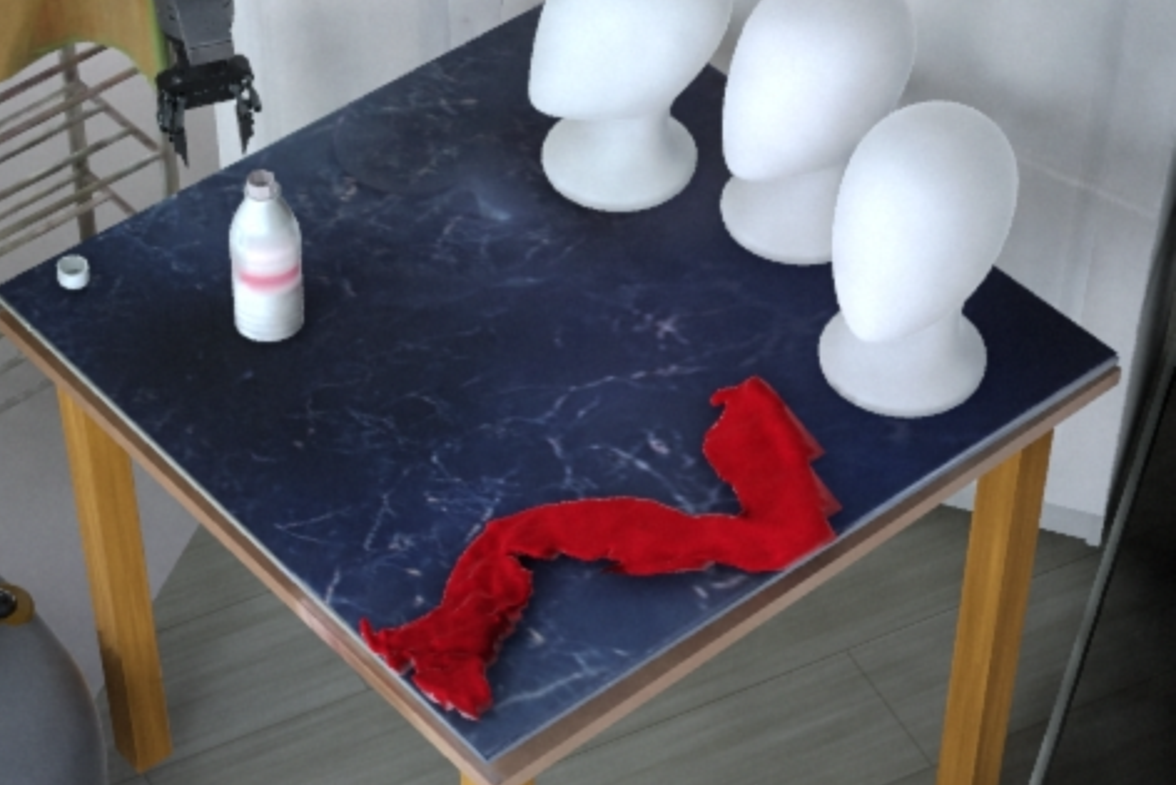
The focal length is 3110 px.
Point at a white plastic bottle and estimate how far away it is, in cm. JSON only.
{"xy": [272, 262], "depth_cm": 302.4}
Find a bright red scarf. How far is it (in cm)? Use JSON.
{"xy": [484, 571], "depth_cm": 284.8}
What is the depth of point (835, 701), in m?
3.704
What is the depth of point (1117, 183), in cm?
343.9
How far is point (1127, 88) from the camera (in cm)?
334.7
